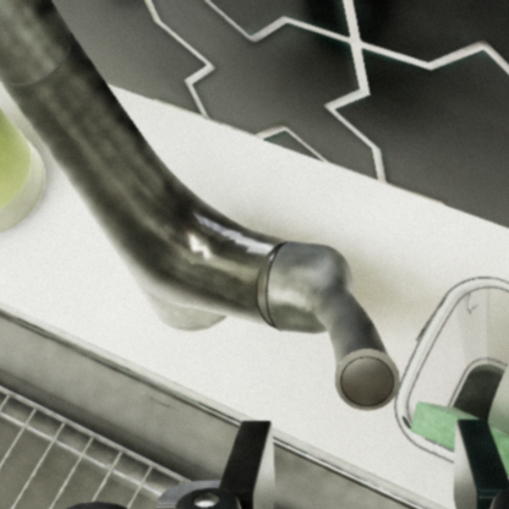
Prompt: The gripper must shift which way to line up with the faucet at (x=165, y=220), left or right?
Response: Left.

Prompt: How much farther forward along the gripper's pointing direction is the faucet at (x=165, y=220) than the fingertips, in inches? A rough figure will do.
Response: 6 in.

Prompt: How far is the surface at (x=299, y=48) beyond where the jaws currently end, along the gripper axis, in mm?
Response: 189 mm.

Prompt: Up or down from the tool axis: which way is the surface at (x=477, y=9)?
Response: Up.

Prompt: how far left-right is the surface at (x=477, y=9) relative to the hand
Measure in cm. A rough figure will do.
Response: 4 cm to the right.

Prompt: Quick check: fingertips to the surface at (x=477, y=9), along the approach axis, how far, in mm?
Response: 119 mm.

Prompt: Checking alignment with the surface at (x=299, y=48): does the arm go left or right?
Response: Left.

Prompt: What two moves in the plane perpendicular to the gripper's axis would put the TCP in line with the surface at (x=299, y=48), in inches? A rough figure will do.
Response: 1 in to the left / 4 in up.

